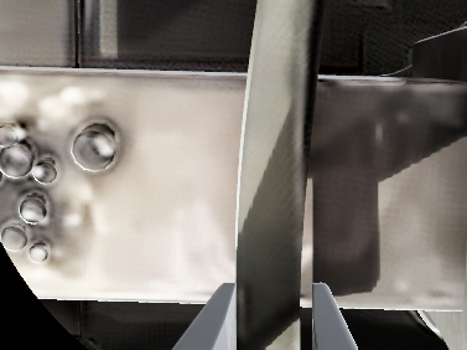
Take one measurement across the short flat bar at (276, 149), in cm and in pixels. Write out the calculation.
Physical span ≈ 1.5 cm
Edges: (240, 146), (309, 152)
Apparent span = √((309 - 240)² + (152 - 146)²) = 69 px
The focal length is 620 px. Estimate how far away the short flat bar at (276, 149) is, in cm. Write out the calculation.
Distance from the camera = focal length · physical span / apparent span = 620 · 1.5 / 69 = 13.5 cm
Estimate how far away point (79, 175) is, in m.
0.155
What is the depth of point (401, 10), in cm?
24.4
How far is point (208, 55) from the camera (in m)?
0.245
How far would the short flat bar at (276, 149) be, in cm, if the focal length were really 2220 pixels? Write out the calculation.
Distance from the camera = focal length · physical span / apparent span = 2220 · 1.5 / 69 = 48.3 cm
